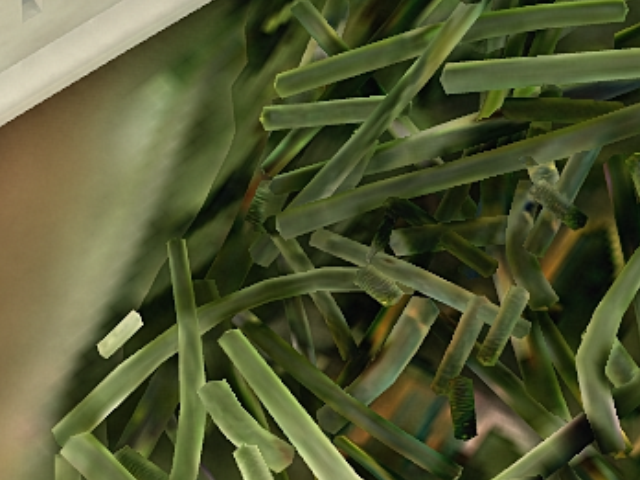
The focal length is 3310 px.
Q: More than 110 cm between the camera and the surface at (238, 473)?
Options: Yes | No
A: No
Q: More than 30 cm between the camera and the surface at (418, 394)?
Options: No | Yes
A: Yes
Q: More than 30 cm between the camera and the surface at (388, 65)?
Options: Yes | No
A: Yes
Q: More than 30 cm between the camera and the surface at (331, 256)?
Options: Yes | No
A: Yes
